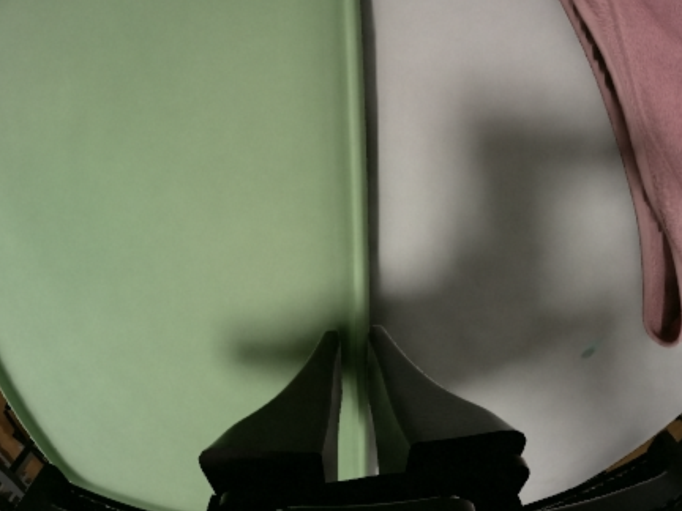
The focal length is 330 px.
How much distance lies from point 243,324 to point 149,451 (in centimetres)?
12.9

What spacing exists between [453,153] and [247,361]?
110 mm

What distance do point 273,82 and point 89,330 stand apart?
5.43 inches

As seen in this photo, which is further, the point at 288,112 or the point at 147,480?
the point at 147,480

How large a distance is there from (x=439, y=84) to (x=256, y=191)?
69 mm

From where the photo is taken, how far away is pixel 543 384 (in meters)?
0.134

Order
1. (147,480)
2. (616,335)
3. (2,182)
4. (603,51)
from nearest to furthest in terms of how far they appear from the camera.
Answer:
(603,51), (2,182), (616,335), (147,480)

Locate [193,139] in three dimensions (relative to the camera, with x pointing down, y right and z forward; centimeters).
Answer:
(-3.8, -4.9, 9.6)

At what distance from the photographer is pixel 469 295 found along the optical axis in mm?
117

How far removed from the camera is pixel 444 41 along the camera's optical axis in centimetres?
8.7

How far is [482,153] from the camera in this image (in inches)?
3.92

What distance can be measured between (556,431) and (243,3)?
0.260 meters

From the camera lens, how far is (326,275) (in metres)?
0.111

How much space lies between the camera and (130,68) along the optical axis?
3.38 inches

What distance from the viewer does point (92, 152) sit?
95mm

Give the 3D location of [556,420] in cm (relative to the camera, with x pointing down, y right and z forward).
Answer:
(9.7, 12.7, 14.5)

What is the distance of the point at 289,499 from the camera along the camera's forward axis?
0.040 m

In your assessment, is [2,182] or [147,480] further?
[147,480]

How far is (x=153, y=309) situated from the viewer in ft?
0.382

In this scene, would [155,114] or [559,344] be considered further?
[559,344]

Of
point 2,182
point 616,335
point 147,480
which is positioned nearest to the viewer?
point 2,182

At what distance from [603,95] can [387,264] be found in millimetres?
112

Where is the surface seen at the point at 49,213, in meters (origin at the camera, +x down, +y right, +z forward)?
(-0.019, -0.128, 0.102)
